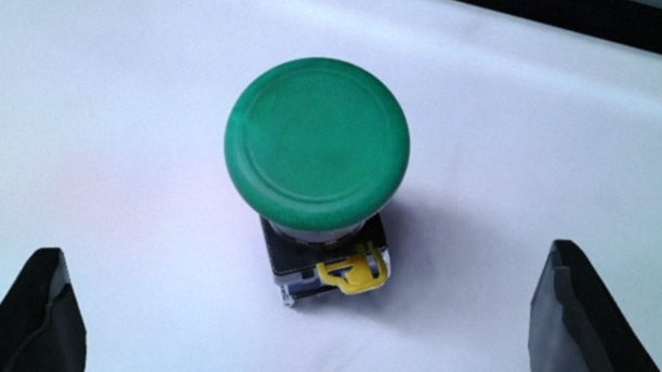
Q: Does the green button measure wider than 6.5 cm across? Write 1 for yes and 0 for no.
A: 0
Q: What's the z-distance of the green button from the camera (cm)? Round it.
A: about 18 cm
